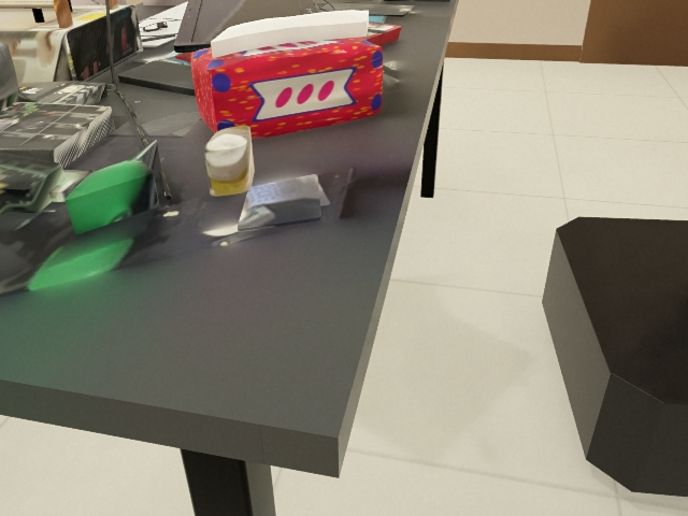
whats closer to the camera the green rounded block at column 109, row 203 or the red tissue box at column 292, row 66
the green rounded block

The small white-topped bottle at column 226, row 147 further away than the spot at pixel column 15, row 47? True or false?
false

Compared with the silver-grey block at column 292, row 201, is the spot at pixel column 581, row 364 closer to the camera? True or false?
false

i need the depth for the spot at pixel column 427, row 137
200.4 cm

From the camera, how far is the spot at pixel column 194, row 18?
100.8 cm

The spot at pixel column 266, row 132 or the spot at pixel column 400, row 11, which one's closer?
the spot at pixel column 266, row 132

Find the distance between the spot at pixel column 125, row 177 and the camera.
48.2 cm

